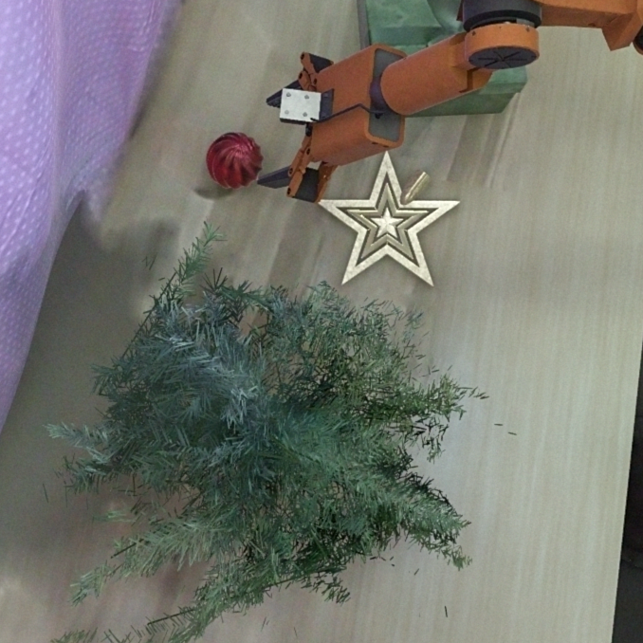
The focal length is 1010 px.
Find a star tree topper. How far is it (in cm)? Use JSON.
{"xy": [422, 181], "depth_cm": 105.9}
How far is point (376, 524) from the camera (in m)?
0.742
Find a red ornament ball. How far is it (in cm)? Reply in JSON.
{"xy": [241, 151], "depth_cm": 103.2}
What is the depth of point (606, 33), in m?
0.748
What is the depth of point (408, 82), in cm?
77.4
